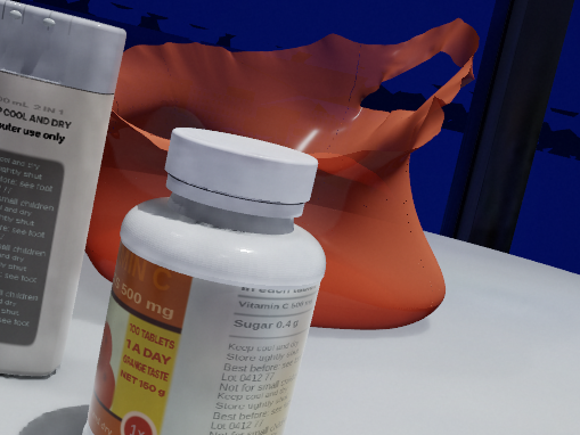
the white bottle @ (17, 271) depth value (cm) = 24.8
estimated depth of the point at (466, 382) (cm) = 35.3
point-to-point distance the point at (395, 358)–the white bottle @ (17, 271) (cm) = 18.3
3D distance between the point at (9, 147) and the point at (259, 294) (cm) = 10.2
the point at (201, 156) distance from viewpoint (cm) = 19.1
real distance the point at (466, 382) to the point at (201, 156) (cm) = 21.0
